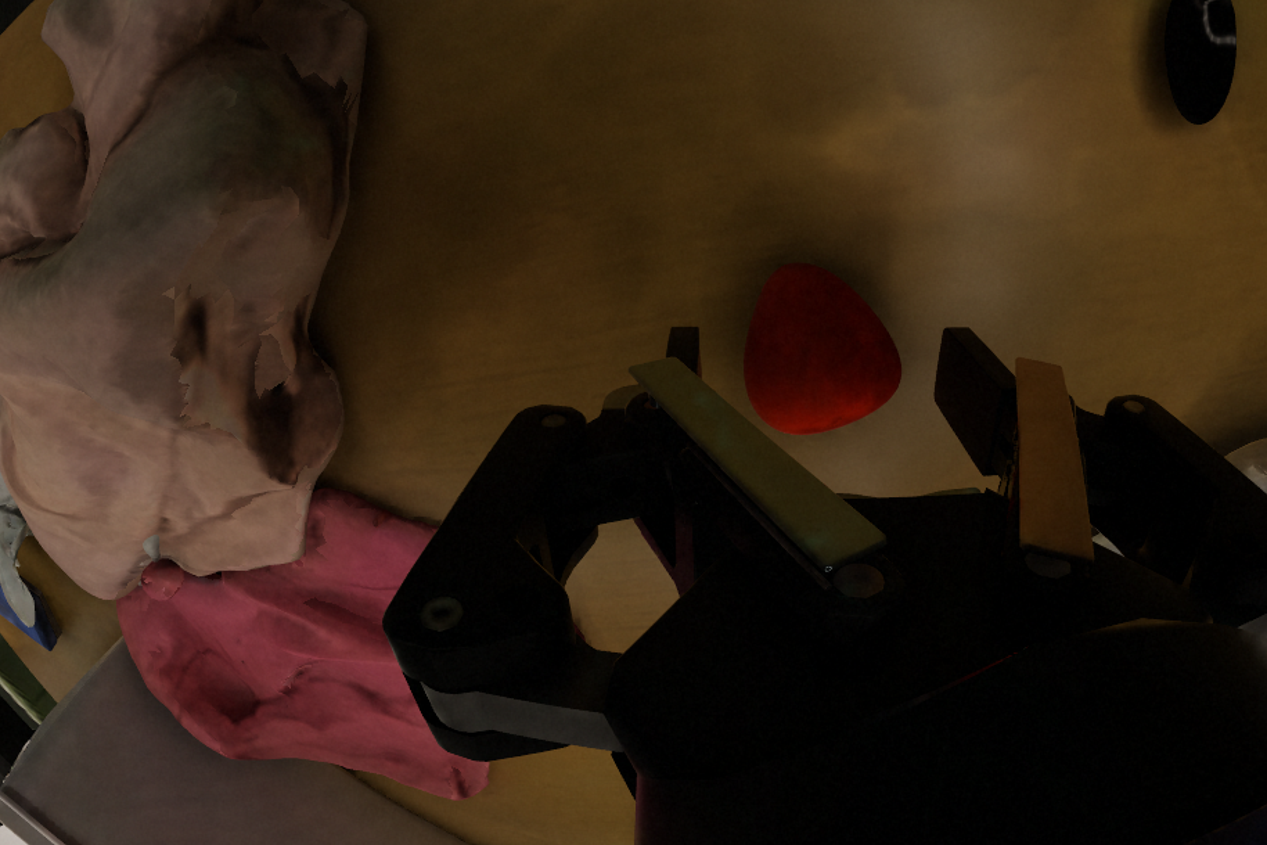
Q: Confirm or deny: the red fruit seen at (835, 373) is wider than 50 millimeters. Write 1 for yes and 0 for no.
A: 0
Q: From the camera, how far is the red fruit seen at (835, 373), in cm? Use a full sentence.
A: The red fruit seen at (835, 373) appears at a camera distance of 16.0 centimeters.
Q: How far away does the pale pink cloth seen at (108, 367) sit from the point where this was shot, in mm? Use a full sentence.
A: In camera coordinates, the pale pink cloth seen at (108, 367) has a depth of 102 millimeters.
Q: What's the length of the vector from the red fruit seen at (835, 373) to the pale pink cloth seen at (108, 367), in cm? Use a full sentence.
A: The red fruit seen at (835, 373) and the pale pink cloth seen at (108, 367) are 17.2 centimeters apart.
